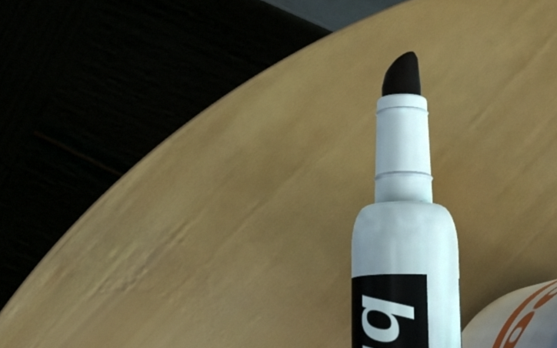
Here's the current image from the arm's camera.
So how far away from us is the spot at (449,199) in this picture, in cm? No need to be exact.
45 centimetres
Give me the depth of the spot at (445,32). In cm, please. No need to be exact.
46 centimetres
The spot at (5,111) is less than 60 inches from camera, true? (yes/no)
Yes
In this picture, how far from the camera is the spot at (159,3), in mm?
1161 millimetres
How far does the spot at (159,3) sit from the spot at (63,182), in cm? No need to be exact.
22 centimetres
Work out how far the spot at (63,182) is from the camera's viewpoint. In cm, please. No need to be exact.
114 centimetres
